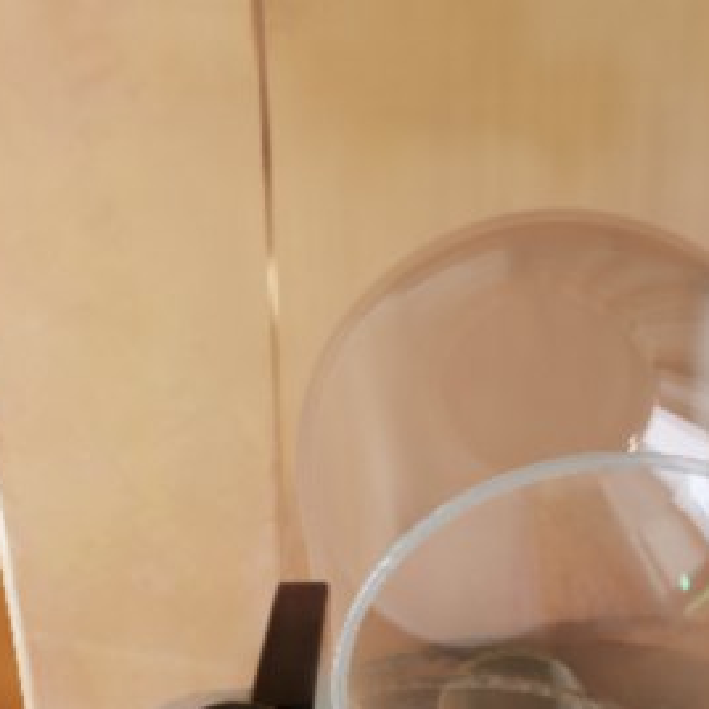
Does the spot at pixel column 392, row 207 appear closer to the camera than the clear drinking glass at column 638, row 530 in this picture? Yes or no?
No
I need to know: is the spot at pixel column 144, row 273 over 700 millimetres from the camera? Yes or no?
No
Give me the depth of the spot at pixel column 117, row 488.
~328 millimetres
